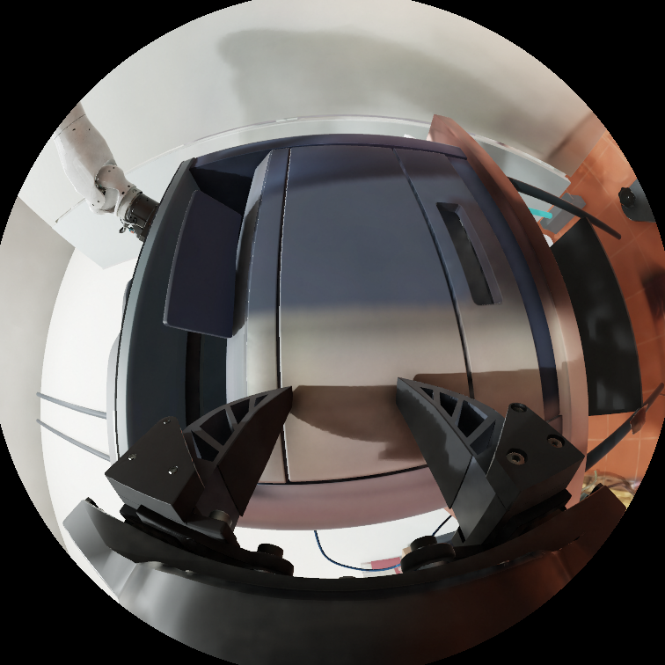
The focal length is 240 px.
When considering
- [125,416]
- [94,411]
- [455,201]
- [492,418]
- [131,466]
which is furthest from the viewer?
[94,411]

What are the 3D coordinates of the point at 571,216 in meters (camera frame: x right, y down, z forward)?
(0.908, -0.442, 0.488)

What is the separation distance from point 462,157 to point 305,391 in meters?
0.309

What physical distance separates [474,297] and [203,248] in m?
0.224

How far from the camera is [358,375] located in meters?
0.124

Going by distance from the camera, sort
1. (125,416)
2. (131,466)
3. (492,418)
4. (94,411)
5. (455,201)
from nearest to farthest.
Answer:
(131,466)
(492,418)
(125,416)
(455,201)
(94,411)

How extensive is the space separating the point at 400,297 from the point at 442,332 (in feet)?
0.107

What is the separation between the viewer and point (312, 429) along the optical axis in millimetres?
116

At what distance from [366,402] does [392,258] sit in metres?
0.092

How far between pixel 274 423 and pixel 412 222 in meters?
0.161

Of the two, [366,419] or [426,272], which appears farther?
[426,272]

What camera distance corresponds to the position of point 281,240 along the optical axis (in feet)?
0.508

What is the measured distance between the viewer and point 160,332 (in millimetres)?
176

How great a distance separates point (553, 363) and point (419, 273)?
0.445ft

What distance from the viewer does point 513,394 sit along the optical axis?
120mm

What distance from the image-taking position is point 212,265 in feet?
0.476

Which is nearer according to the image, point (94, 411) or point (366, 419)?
point (366, 419)

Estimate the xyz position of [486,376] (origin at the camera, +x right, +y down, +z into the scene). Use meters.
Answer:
(0.096, 0.027, 0.124)

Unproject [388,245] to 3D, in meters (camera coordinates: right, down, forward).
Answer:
(0.038, -0.058, 0.149)

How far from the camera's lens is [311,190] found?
0.548 ft

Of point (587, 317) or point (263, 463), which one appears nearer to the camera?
point (263, 463)

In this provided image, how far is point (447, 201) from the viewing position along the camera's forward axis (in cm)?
16.9

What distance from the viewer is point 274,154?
0.188 meters
